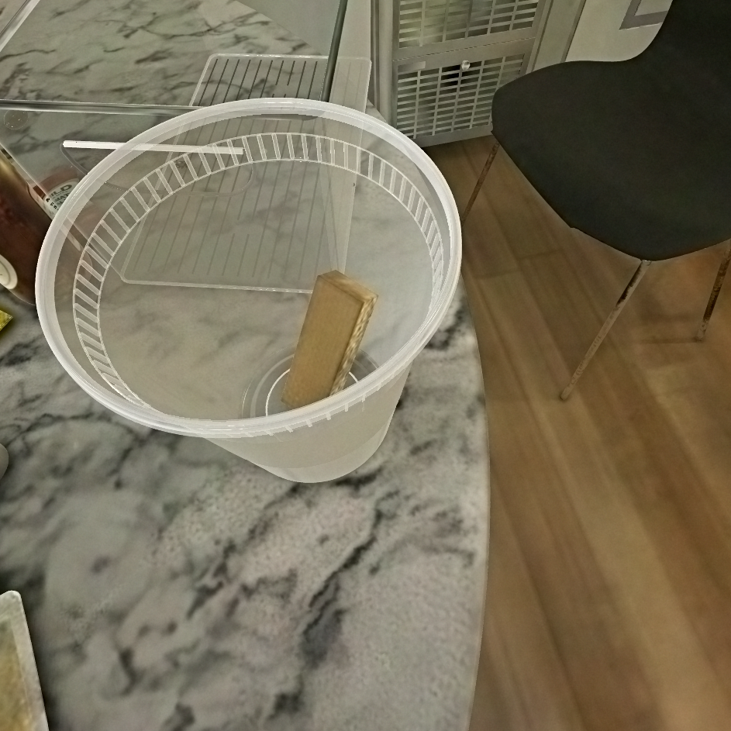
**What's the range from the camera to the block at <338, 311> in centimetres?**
20.2 centimetres

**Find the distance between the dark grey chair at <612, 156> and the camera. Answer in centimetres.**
74.5 centimetres

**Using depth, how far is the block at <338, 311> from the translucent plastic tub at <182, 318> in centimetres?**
6.6 centimetres

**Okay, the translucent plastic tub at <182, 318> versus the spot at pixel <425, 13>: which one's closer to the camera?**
The translucent plastic tub at <182, 318>

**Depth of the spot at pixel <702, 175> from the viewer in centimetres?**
73.9 centimetres

